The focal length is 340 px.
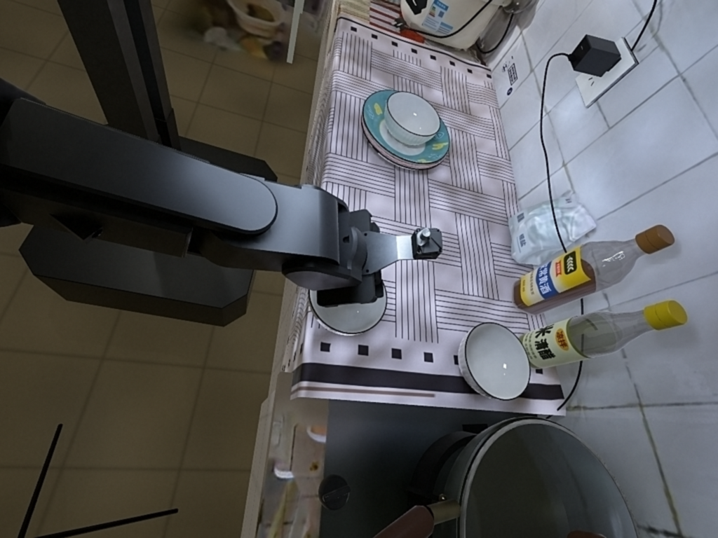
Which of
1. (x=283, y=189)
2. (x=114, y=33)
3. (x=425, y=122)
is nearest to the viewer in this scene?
(x=283, y=189)

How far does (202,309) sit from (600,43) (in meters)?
1.134

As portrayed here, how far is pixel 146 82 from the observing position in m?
0.727

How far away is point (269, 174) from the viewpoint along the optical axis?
1273 millimetres

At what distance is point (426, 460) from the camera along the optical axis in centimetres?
51.8

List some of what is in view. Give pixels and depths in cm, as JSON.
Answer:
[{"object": "white ribbed bowl", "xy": [490, 374], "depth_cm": 55.2}, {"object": "black power adapter", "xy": [583, 61], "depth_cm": 58.6}, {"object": "yellow capped vinegar bottle", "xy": [622, 328], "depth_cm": 44.3}, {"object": "brown capped cooking wine", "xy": [582, 274], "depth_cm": 51.0}]

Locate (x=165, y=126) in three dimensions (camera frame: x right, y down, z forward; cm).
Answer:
(-47.4, -35.0, 82.7)

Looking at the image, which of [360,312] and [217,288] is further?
[217,288]

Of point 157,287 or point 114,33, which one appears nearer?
point 114,33

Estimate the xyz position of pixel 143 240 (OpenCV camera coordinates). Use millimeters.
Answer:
(-151, -20, 236)

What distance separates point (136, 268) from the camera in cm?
98.7

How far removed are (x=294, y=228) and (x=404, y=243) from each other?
129 mm

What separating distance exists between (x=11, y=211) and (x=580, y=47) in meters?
0.796

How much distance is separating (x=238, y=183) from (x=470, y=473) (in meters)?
0.395

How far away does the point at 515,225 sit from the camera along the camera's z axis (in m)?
0.696

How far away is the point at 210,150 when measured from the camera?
48.60 inches

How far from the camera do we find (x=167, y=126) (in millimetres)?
831

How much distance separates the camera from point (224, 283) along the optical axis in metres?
1.050
